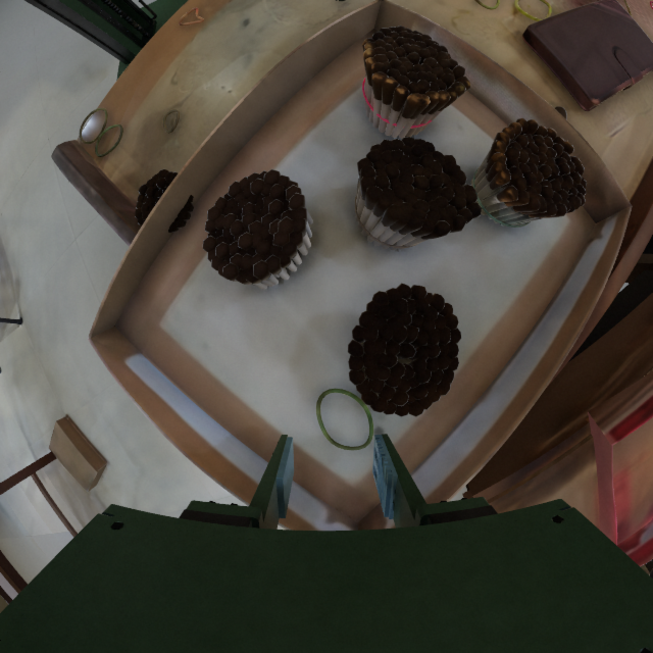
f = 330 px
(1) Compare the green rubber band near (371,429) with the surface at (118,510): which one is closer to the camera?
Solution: surface at (118,510)
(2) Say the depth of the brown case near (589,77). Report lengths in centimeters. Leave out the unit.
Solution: 16.0
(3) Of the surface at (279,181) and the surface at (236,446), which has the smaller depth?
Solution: surface at (279,181)
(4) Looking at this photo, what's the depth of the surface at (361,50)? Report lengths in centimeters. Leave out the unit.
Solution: 19.6
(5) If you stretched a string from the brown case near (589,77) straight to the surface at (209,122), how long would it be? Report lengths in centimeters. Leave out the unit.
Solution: 32.9
